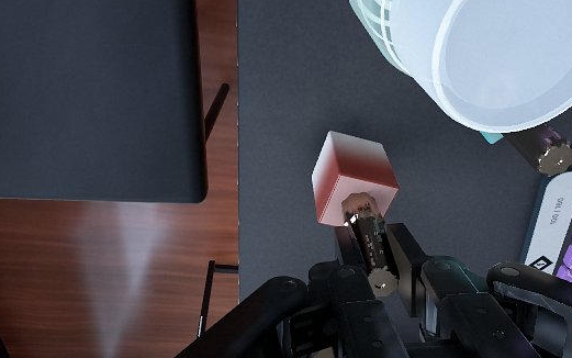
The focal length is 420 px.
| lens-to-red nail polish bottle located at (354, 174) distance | 18.4 cm |
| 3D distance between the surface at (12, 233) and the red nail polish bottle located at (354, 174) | 133.9 cm |
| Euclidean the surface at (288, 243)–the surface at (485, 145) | 13.9 cm |
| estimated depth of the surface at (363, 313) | 9.8 cm |
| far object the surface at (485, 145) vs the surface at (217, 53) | the surface at (217, 53) |
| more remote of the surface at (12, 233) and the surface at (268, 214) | the surface at (12, 233) |
